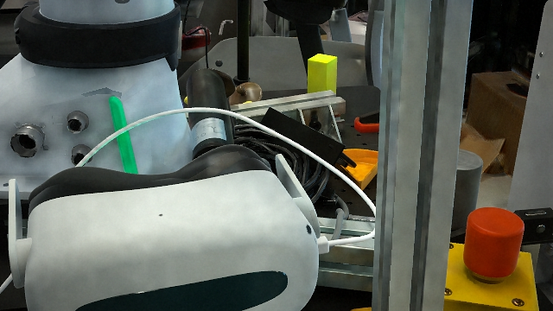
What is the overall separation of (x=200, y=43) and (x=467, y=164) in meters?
1.472

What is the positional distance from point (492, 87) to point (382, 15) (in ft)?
3.693

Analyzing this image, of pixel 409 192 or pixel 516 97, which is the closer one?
pixel 409 192

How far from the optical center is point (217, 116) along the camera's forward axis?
65.6 cm

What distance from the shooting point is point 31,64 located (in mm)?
553

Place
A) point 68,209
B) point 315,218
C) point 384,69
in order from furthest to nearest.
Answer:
point 315,218 > point 68,209 > point 384,69

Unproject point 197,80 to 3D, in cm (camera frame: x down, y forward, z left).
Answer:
(-8.0, 72.6, 8.4)

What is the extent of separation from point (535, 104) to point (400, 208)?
75.3cm

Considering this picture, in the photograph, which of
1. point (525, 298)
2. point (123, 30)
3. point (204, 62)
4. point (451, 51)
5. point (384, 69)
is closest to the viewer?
point (451, 51)

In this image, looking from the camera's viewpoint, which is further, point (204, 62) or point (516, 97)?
point (516, 97)

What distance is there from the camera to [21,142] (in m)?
0.554

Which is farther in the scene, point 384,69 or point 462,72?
point 384,69

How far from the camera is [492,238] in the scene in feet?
1.450

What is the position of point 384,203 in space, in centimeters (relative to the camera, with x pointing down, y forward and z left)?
(2.4, 33.8, -5.4)

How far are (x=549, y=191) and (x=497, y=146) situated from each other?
144.1 cm

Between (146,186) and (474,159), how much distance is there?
12.60 inches

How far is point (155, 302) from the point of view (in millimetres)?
371

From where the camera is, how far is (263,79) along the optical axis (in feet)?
5.316

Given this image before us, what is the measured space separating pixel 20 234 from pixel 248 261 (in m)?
0.150

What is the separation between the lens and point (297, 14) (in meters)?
1.336

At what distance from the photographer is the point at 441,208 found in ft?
1.056

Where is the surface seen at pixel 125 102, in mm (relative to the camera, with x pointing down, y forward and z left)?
(-42, 543, 120)

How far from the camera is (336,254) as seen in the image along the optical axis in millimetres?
519
